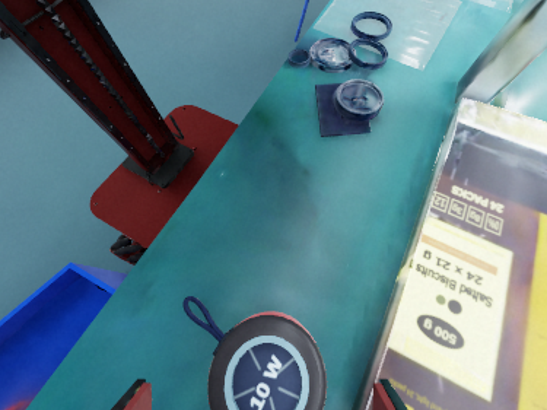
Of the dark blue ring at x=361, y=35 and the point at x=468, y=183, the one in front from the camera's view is the point at x=468, y=183.
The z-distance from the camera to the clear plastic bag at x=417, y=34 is 399 millimetres.
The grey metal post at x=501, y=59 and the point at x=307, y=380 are 403 millimetres apart.
